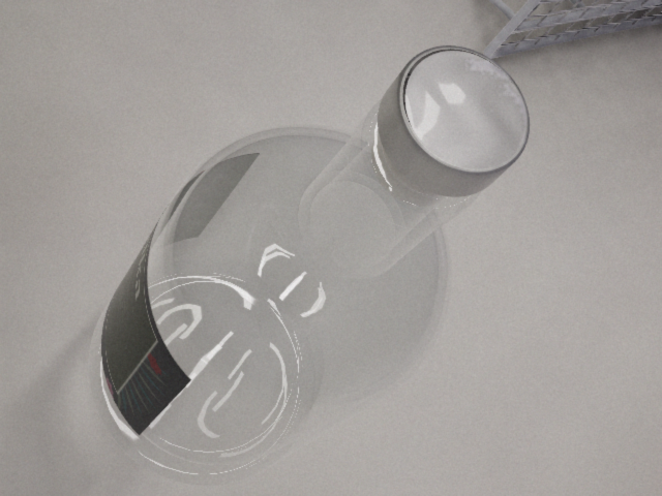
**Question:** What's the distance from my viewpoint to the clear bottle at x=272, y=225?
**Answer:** 33.1 cm.

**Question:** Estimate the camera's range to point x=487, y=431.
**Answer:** 51.7 cm.

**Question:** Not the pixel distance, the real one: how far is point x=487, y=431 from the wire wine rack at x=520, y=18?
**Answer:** 19.0 cm.

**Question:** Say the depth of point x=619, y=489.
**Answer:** 53.0 cm.

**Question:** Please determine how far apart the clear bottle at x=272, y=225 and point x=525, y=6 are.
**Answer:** 26.0 cm.

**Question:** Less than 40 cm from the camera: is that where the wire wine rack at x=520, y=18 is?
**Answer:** Nope.

